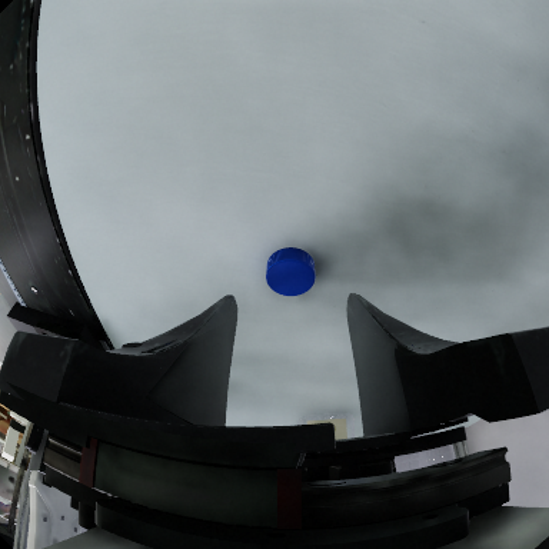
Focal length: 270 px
**Question:** Should the TCP slide left or right to align with pixel (463, 306)?
**Answer:** Right.

**Question:** How far does the arm still need to advance before the fingertips are even with the blue bottle cap (m)? Round it.
**Answer:** 0.02 metres.

**Question:** how far sideways is pixel (250, 60) from the tool tip
(in m) Round it.
**Answer:** 0.02 metres to the left.

**Question:** How much does the wrist need to advance for the fingertips to be even with pixel (463, 306) (m)? Round it.
**Answer:** 0.02 metres.

**Question:** find the forward offset of pixel (250, 60) from the fingertips along the tool axis
(in m) Round it.
**Answer:** 0.05 metres.

